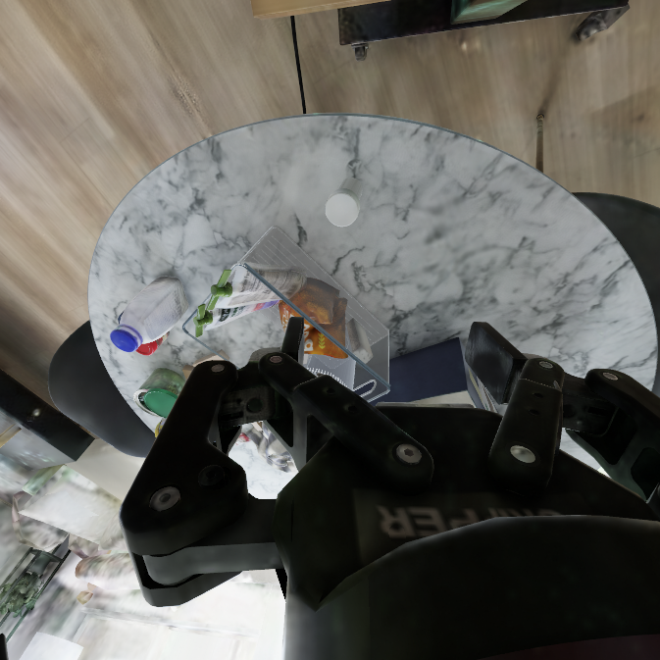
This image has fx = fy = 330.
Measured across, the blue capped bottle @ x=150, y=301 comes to seventy millimetres.
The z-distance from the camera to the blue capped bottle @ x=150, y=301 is four hundred eighty-six millimetres.
